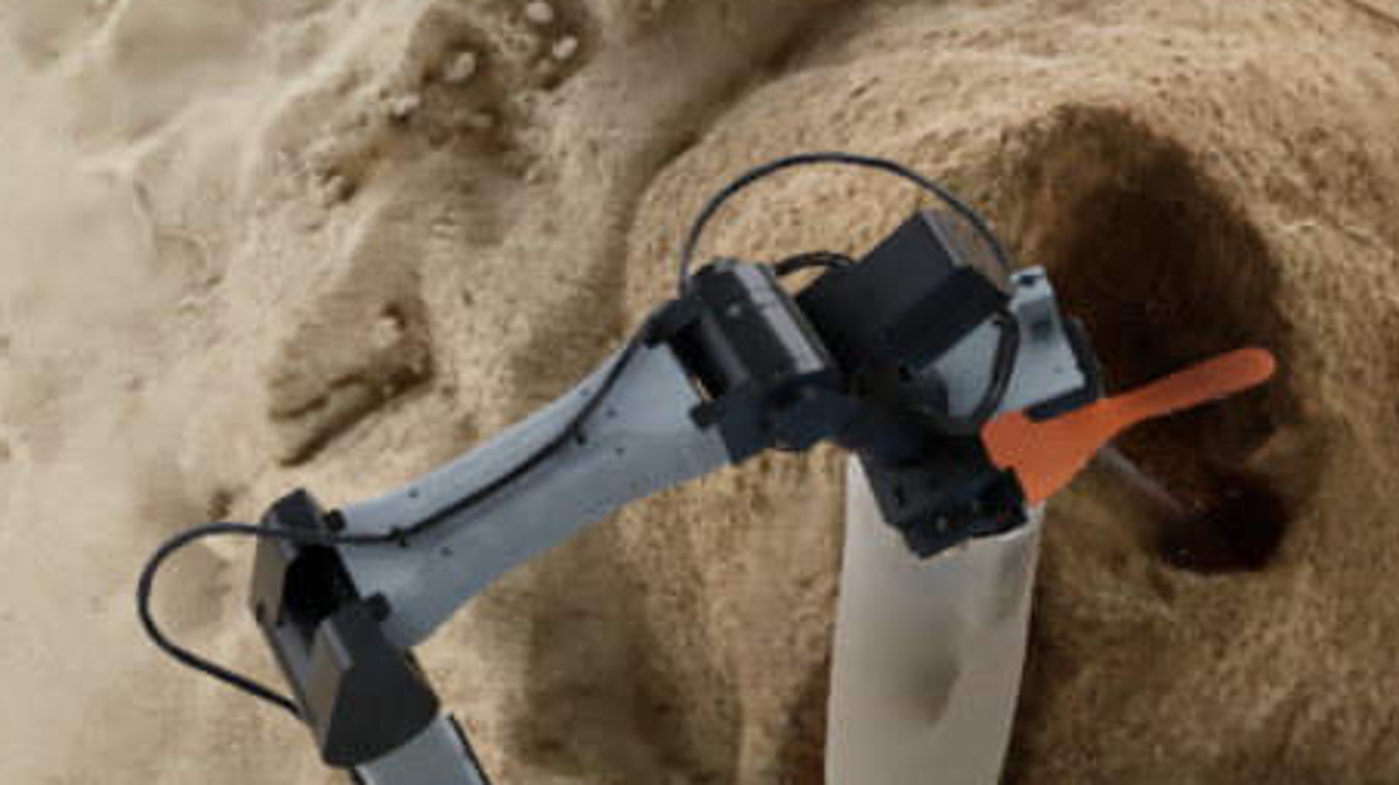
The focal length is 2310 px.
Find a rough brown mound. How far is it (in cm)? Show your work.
Pixel: (1329, 465)
Opposite edges: (1239, 483), (1373, 440)
Size in the image = √((1373 - 1239)² + (483 - 440)²) = 141 px
Physical size ≈ 8.7 cm
Depth = focal length · physical size / size in the image = 2310 · 8.7 / 141 = 142.5 cm
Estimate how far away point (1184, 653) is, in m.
1.427
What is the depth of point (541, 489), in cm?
105.4
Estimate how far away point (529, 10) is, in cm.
181.9
